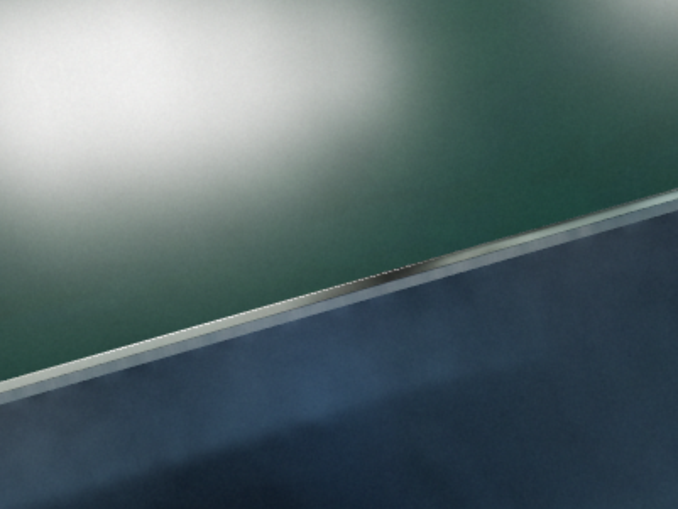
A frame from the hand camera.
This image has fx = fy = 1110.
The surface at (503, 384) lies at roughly 95 cm from the camera.
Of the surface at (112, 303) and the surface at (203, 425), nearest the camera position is the surface at (112, 303).
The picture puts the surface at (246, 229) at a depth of 17 cm.
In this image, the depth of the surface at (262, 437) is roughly 94 cm.
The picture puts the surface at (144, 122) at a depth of 18 cm.
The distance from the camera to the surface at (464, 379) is 95 cm.
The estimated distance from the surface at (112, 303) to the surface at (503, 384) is 80 cm.
